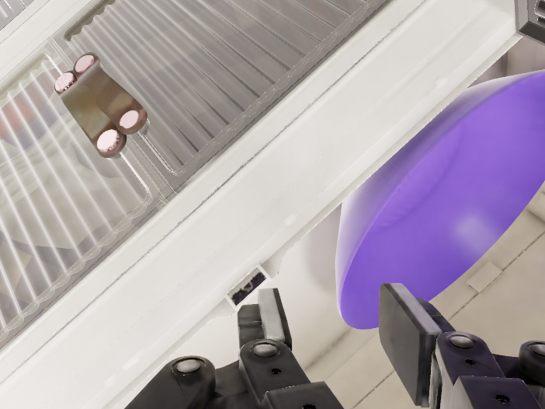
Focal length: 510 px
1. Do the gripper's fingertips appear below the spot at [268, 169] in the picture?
yes
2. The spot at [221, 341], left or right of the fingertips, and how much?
3.5 cm left
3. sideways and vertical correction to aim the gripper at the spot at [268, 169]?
0.9 cm left / 3.3 cm up
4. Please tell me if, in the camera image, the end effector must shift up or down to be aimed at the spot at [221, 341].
down
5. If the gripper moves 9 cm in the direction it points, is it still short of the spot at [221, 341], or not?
yes
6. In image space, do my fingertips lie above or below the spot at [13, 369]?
above
